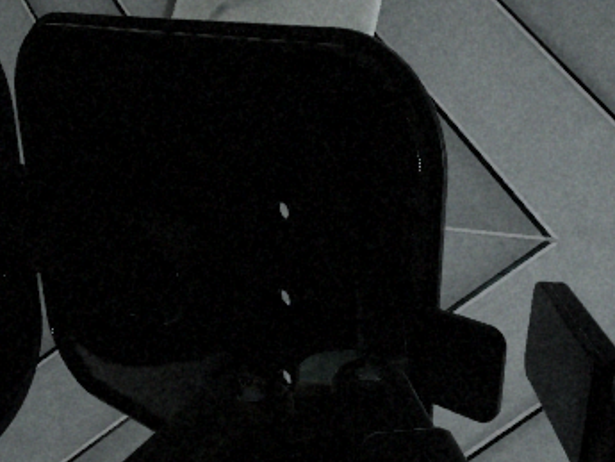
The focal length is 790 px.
Please compare pixel (198, 275) and pixel (255, 404) and say which is nearer to the camera. Tell me briefly. Answer: Depth-wise, of pixel (198, 275) and pixel (255, 404), the nearer is pixel (255, 404).
Kindly provide the distance between pixel (576, 211) and pixel (34, 341). Answer in cm. Tell me briefly. Answer: The direct distance between pixel (576, 211) and pixel (34, 341) works out to 23.9cm.
So is pixel (516, 72) further from the camera than 20cm, would you say? Answer: yep
How far off is pixel (409, 448) from whoever took this picture? Answer in cm. Tell me briefly. Answer: Pixel (409, 448) lies at roughly 9.8cm from the camera.
In this picture, how far from the camera is pixel (576, 211)? Answer in cm. Tell me briefly. Answer: Pixel (576, 211) appears at a camera distance of 36.2cm.
Report the depth value at pixel (34, 341). Answer in cm. Tell me briefly. Answer: The range from the camera to pixel (34, 341) is 26.5cm.
Depth of pixel (20, 341) from the viewer? Answer in cm. Tell me briefly. Answer: Looking through the camera, pixel (20, 341) is about 26.5cm away.
